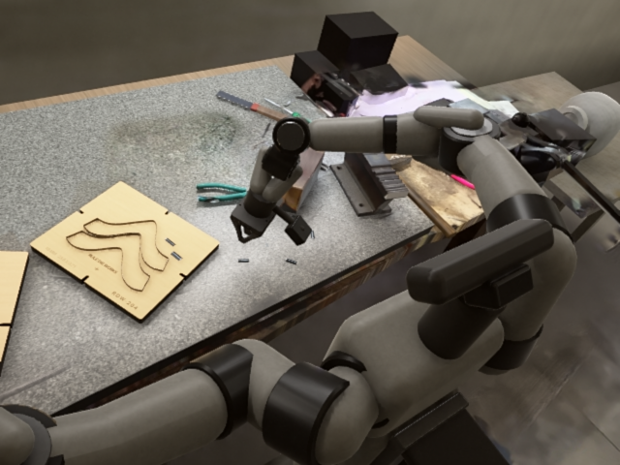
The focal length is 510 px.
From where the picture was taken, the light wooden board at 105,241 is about 0.990 m away.
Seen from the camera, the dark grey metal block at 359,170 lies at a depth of 1.267 m.
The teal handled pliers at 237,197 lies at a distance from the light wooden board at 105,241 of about 0.304 m.
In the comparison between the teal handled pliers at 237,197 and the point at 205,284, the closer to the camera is the point at 205,284.
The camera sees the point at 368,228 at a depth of 1.211 m.
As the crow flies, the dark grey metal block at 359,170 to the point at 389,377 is 0.800 m.
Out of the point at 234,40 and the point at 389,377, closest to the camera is the point at 389,377.
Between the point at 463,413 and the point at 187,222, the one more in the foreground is the point at 463,413.
